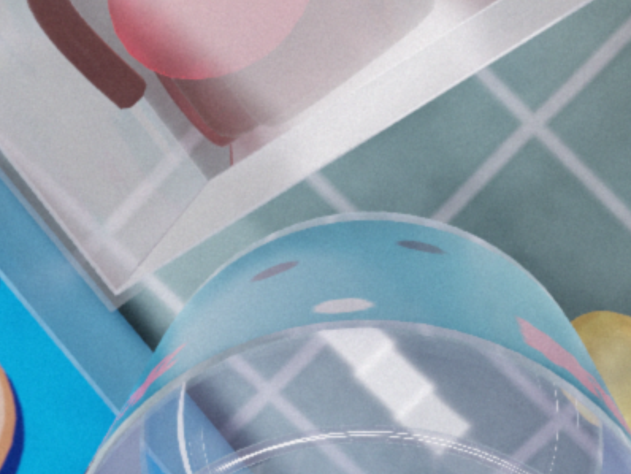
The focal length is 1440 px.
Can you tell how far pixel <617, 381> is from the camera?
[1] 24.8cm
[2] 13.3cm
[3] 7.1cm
1
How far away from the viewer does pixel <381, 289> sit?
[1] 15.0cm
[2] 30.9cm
1
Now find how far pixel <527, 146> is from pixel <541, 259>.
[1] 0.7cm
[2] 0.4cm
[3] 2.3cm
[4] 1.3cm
3
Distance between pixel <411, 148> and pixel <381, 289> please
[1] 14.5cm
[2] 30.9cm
1
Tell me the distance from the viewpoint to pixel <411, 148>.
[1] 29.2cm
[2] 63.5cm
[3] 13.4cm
1
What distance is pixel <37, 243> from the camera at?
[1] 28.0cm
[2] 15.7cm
1
